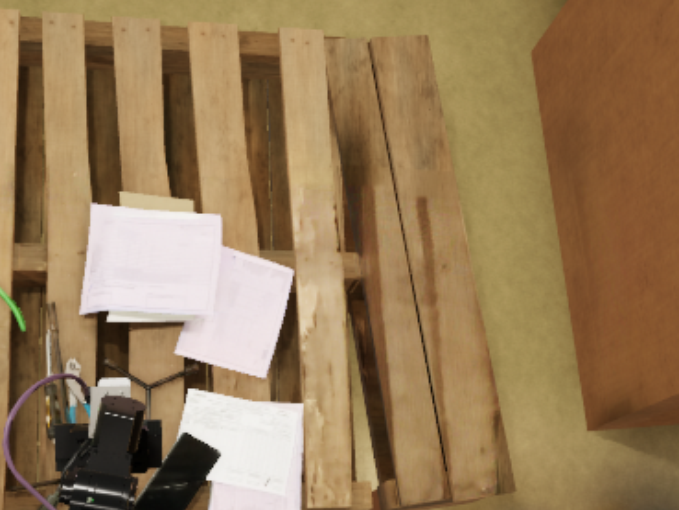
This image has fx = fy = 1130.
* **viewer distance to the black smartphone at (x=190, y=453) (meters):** 1.93
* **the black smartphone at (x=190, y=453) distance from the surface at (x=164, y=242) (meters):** 0.37
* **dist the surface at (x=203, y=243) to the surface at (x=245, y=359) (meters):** 0.22
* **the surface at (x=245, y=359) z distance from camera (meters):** 2.01
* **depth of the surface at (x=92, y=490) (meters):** 1.35
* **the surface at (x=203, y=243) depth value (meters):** 2.04
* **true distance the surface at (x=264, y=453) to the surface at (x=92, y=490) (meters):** 0.64
